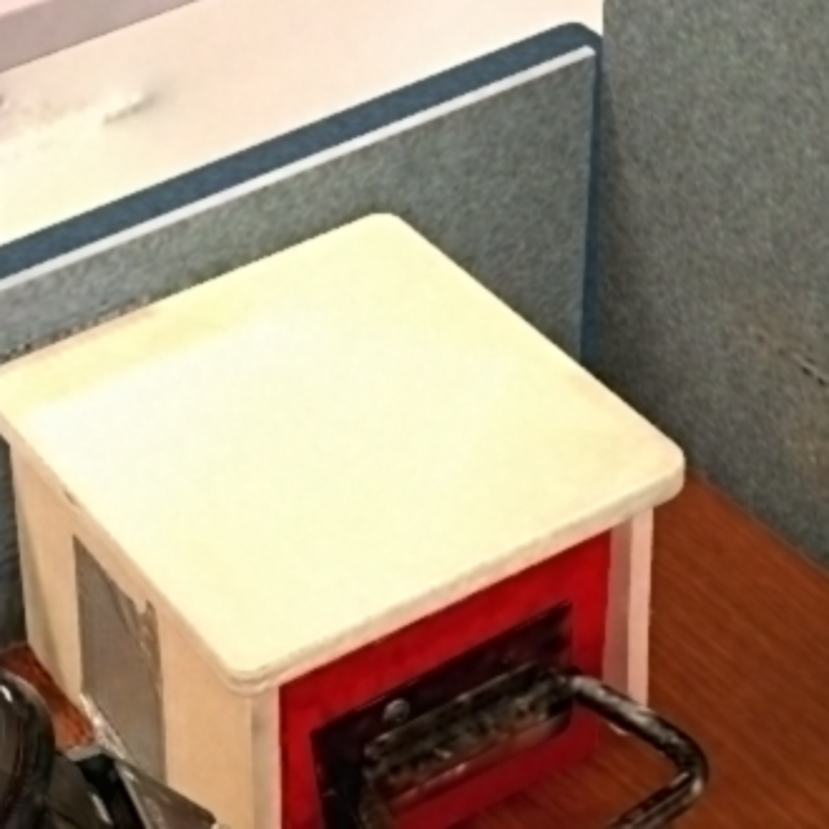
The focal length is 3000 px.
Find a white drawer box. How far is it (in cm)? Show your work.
Pixel: (310, 465)
Endpoints: (25, 623), (640, 415)
Size in pixels = √((640 - 25)² + (623 - 415)²) = 649 px
Physical size ≈ 20.3 cm
Depth = focal length · physical size / size in pixels = 3000 · 20.3 / 649 = 93.8 cm
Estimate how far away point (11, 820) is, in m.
0.571
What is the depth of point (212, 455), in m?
0.860
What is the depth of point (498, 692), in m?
0.853
